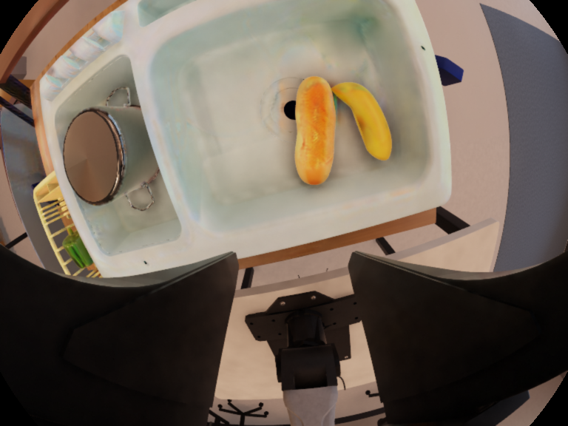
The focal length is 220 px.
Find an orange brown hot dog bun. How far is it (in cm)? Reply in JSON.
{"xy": [316, 109], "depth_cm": 17.0}
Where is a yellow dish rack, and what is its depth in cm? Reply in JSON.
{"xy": [47, 184], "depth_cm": 18.5}
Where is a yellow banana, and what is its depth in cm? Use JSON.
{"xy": [370, 109], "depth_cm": 16.5}
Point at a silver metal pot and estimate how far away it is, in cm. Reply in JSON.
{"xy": [122, 154], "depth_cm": 13.7}
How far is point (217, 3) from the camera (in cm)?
10.7
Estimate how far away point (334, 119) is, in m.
0.177
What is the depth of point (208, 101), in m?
0.187
